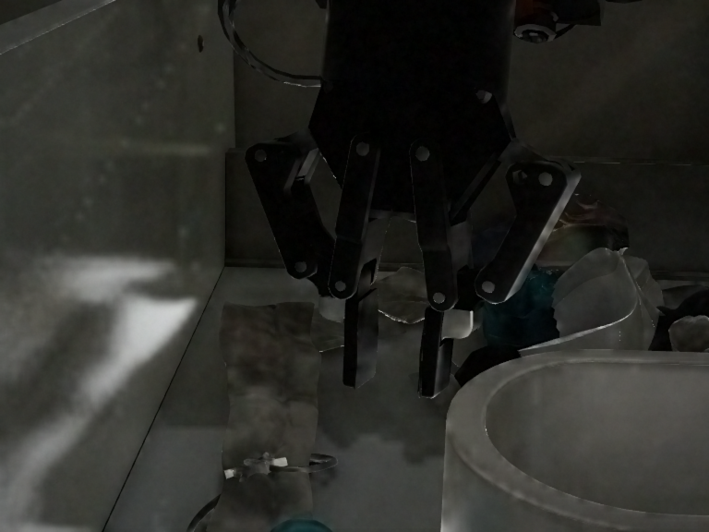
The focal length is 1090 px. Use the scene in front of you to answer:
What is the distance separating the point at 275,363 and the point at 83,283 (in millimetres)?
146

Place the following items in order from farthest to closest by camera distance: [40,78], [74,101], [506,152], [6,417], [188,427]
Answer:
[188,427]
[506,152]
[74,101]
[40,78]
[6,417]

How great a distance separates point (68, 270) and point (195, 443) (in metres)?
0.139

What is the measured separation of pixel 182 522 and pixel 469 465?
0.461 feet

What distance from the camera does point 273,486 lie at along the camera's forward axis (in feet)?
1.373

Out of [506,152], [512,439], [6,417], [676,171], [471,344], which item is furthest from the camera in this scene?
[676,171]

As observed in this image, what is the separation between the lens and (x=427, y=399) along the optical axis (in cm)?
51.6

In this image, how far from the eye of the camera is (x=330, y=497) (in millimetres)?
435

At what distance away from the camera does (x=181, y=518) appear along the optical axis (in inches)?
16.53

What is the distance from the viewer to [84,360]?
1.249 feet

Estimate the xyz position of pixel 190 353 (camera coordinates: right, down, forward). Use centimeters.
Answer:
(-8.4, 4.5, 56.0)

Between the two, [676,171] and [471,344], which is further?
[676,171]

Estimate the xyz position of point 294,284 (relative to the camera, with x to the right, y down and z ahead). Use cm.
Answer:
(-3.6, 1.1, 65.2)

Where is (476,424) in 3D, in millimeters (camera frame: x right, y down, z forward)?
(39, 50, 348)

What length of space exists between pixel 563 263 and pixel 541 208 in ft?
0.562

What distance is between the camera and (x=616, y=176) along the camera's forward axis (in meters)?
0.664

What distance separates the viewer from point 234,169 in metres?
0.673

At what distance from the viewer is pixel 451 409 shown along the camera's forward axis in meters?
0.358

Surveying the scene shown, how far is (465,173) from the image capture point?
1.381 feet

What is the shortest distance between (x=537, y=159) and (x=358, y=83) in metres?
0.074

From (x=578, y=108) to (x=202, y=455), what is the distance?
359 mm

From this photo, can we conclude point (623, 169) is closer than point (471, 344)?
No
